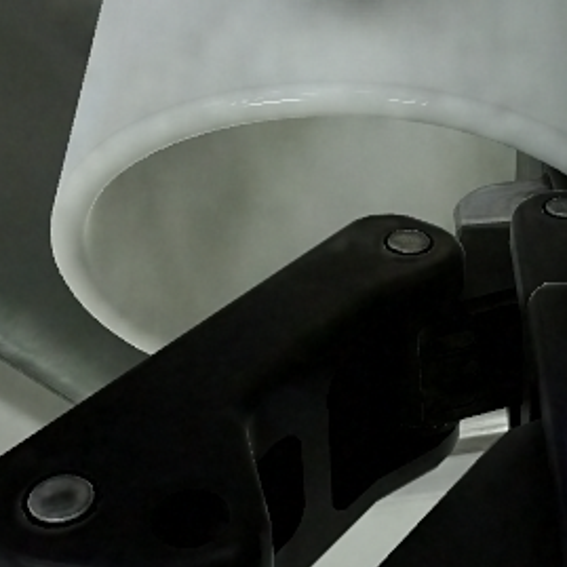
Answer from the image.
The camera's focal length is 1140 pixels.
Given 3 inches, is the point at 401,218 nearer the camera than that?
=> No
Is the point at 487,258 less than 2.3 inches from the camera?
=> No
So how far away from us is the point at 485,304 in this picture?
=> 4.7 inches
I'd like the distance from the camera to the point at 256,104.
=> 4.6 inches
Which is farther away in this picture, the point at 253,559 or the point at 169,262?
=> The point at 169,262
